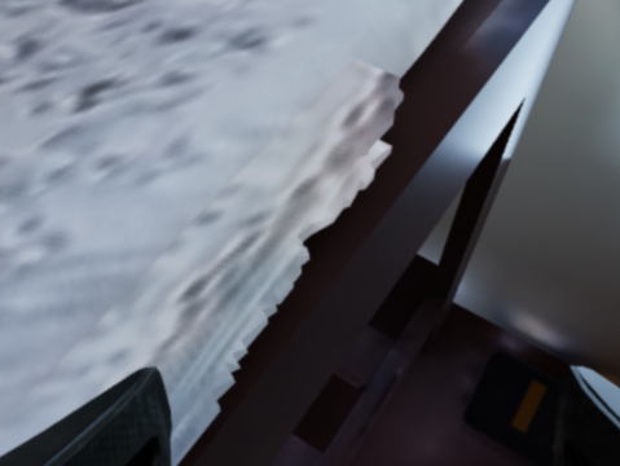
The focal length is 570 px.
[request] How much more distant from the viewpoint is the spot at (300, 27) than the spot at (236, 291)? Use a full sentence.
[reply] Seen from the camera, the spot at (300, 27) lies further off than the spot at (236, 291) by about 0.061 meters.
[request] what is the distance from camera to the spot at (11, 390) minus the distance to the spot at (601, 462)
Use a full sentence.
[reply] The distance from the camera to the spot at (11, 390) minus the distance to the spot at (601, 462) comes out to 0.059 meters.
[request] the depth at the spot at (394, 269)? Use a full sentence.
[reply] Measured from the camera, the spot at (394, 269) is 0.252 meters away.
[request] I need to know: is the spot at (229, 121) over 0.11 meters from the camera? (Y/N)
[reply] Y.
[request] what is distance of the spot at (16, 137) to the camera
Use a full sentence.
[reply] Judging by eye, the spot at (16, 137) is 0.179 meters from the camera.
